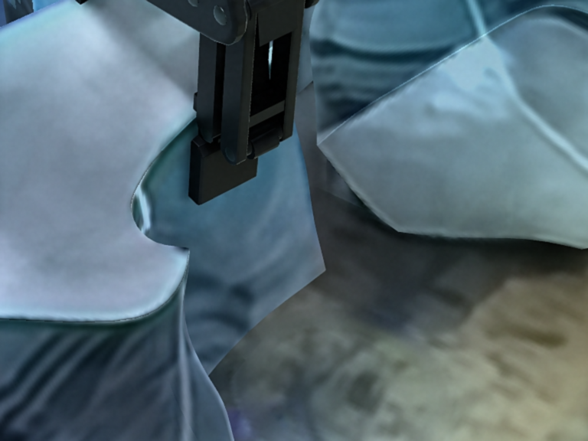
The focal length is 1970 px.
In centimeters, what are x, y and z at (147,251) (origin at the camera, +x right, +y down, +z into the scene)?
(-3.3, 0.7, 43.9)

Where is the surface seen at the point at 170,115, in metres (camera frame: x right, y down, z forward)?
(-0.029, -0.025, 0.467)

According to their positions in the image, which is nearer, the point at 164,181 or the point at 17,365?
the point at 17,365

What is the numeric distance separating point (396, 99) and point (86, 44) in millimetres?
141

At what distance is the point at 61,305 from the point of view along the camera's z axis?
1.396ft

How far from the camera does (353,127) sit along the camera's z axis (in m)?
0.610

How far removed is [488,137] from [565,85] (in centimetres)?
3.4

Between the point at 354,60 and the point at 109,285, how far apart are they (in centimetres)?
20.5

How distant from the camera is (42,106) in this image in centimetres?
47.0

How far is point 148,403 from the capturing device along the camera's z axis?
18.17 inches

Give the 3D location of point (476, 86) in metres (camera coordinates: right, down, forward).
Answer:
(0.054, -0.040, 0.587)

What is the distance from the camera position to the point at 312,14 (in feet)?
2.126

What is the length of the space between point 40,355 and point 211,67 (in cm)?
7.6

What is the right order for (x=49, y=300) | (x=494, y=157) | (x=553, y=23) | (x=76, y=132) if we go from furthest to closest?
(x=494, y=157)
(x=553, y=23)
(x=76, y=132)
(x=49, y=300)

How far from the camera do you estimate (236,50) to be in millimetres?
435

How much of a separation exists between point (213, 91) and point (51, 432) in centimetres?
9.0

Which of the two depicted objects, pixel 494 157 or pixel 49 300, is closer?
pixel 49 300

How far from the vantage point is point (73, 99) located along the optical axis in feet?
1.547

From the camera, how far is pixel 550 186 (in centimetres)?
60.9

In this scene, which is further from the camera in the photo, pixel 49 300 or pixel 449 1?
pixel 449 1

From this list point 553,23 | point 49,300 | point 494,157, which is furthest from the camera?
point 494,157

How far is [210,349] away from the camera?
53.9 cm

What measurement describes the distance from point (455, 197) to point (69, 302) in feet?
0.712
